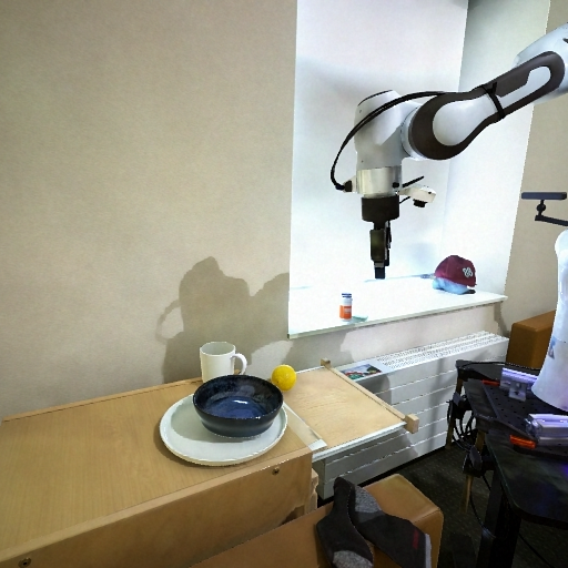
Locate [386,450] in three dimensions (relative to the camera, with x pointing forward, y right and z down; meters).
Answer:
(1.408, 0.399, 0.650)

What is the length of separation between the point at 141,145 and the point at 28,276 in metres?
0.407

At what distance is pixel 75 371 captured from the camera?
0.925m

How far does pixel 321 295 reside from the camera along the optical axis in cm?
173.1

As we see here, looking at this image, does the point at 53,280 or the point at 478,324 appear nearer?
the point at 53,280

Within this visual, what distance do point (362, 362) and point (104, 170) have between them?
1073 mm

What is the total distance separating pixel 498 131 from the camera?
1.769m

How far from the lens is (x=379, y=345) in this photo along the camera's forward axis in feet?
4.774

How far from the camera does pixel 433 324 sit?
1.594m

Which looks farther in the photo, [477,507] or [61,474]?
[477,507]

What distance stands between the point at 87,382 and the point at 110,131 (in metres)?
0.631

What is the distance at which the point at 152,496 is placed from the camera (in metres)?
0.590

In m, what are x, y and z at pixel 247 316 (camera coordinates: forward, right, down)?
(1.136, -0.113, 0.103)

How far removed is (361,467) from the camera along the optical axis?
1357 millimetres

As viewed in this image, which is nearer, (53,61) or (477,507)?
(53,61)

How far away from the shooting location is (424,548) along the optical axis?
57.3 cm

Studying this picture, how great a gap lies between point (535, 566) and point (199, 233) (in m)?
1.590
